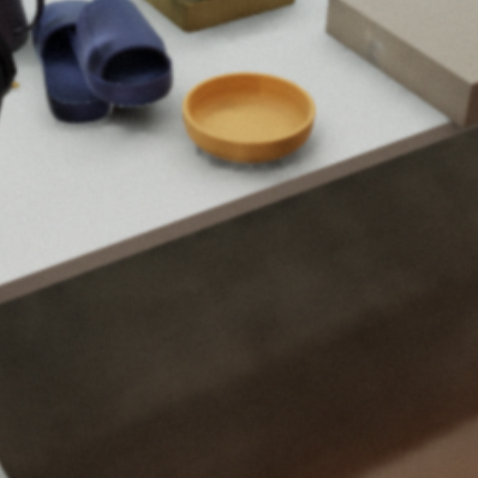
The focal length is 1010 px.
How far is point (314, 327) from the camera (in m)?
2.023
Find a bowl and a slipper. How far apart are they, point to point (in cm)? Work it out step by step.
Bowl: at (222, 111), depth: about 123.8 cm
Slipper: at (128, 71), depth: about 122.3 cm
Gap in the image plane: about 12.3 cm
Depth gap = 123.8 - 122.3 = 1.5 cm
Distance = sqrt(gap in the image plane^2 + depth gap^2) = sqrt(12.3^2 + 1.5^2) = 12.4 cm
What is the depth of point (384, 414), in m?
1.849
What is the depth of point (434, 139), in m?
1.238
